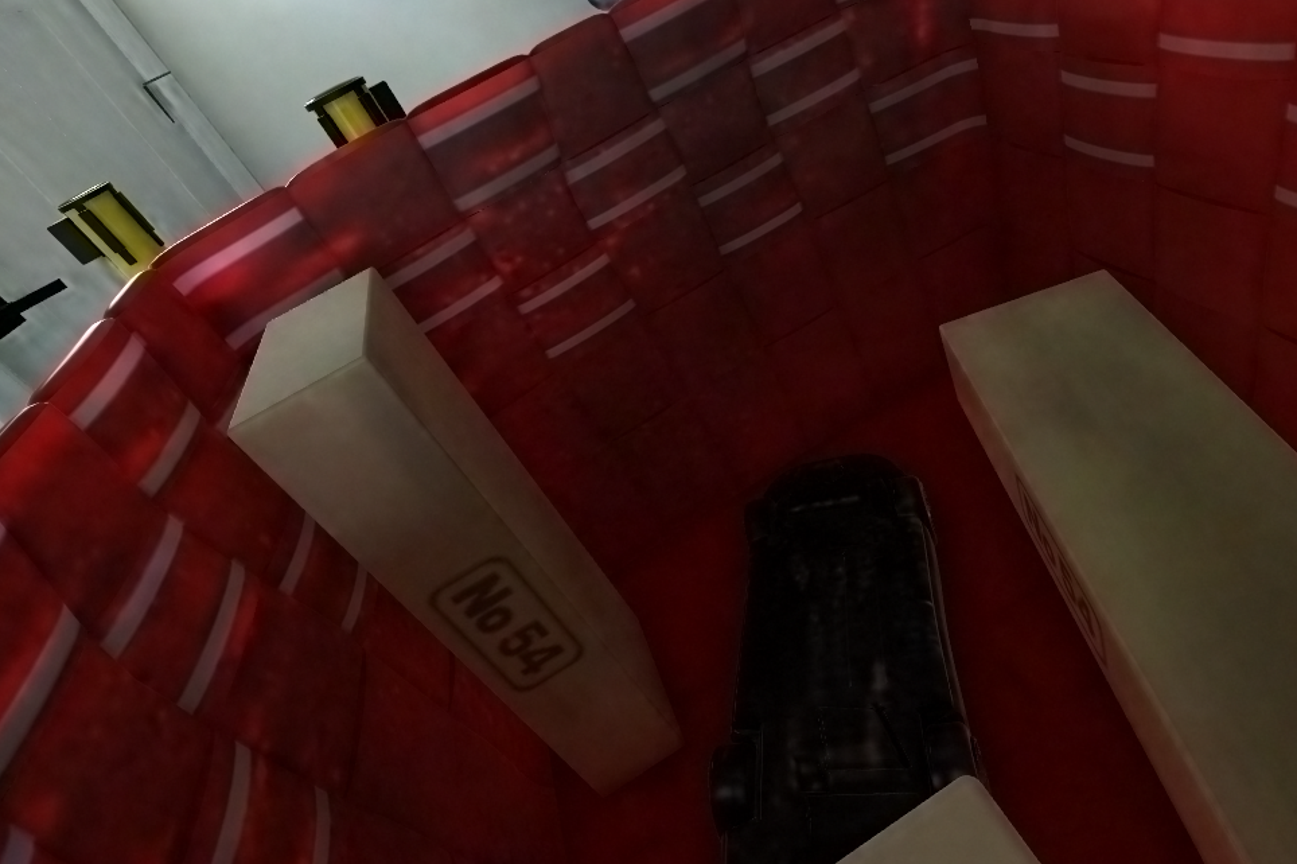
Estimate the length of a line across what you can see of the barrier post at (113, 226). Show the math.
True span ≈ 10.3 cm
Edges: (79, 261), (134, 206)
Span in the image = sqrt((134 - 79)^2 + (261 - 206)^2) = 78 px
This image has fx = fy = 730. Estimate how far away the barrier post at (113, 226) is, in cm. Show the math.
Depth = focal length * true span / span in the image = 730 * 10.3 / 78 = 96.4 cm
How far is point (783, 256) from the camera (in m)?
0.128
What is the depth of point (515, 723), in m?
0.111
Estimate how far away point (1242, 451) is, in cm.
7.4
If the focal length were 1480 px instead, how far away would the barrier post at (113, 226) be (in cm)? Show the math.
Depth = focal length * true span / span in the image = 1480 * 10.3 / 78 = 195.4 cm
